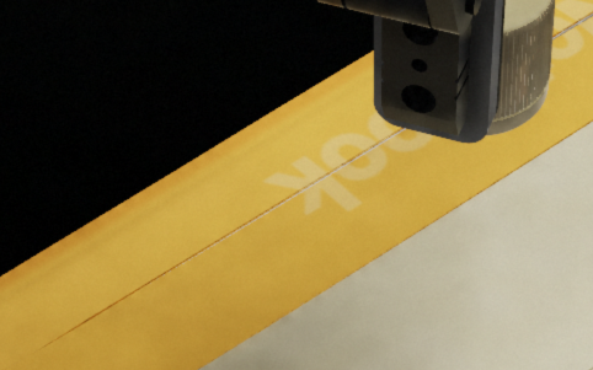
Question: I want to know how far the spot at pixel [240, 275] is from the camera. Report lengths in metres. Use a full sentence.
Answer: The spot at pixel [240, 275] appears at a camera distance of 0.428 metres.

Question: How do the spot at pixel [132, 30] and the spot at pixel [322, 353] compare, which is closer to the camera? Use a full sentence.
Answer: Comparing the spot at pixel [132, 30] with the spot at pixel [322, 353], the nearer to the camera is the spot at pixel [322, 353].

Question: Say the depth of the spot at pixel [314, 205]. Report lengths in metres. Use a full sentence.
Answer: The spot at pixel [314, 205] lies at roughly 0.443 metres from the camera.

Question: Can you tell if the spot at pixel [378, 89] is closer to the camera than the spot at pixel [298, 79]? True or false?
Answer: True

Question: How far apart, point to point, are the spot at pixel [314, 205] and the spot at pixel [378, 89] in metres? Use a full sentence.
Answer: The distance separating the spot at pixel [314, 205] and the spot at pixel [378, 89] is roughly 0.083 metres.

